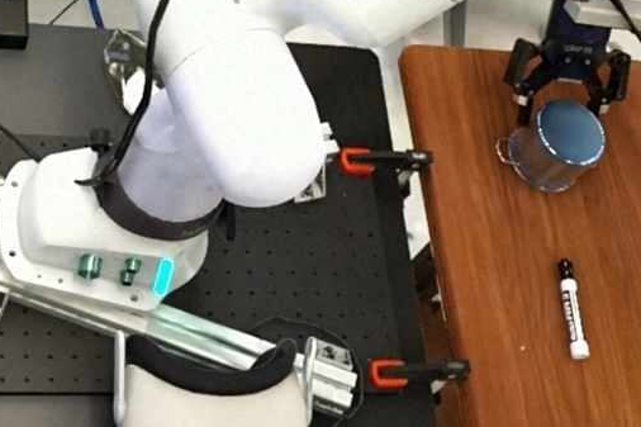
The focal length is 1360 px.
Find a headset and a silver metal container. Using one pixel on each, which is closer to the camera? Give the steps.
Headset: at (227, 423), depth ≈ 127.5 cm
Silver metal container: at (552, 148), depth ≈ 160.4 cm
Compare the depths: 127.5 < 160.4
Closer: headset
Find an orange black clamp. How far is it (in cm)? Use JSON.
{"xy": [362, 160], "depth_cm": 161.7}
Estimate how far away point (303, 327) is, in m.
1.51
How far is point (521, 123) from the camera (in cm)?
164.7
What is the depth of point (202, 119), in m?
1.11
